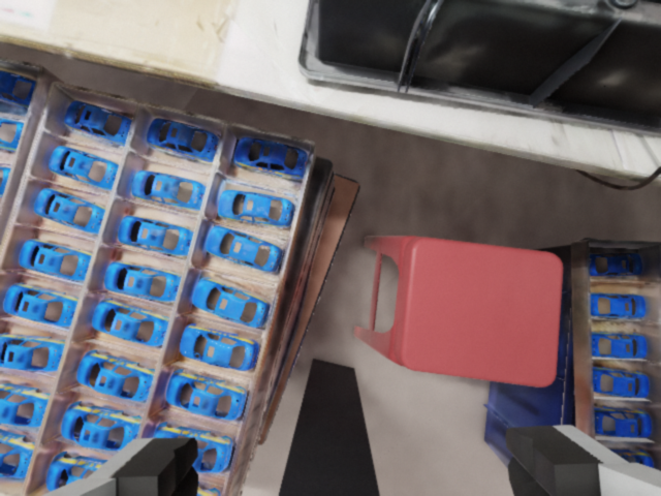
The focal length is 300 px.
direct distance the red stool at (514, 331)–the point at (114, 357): 0.693 metres
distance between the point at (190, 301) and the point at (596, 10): 0.567 metres
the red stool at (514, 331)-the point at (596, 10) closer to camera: the point at (596, 10)
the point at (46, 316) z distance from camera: 0.513 metres
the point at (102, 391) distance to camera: 0.464 metres
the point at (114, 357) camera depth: 0.502 metres
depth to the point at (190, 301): 0.502 metres
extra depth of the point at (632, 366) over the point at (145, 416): 0.187 metres
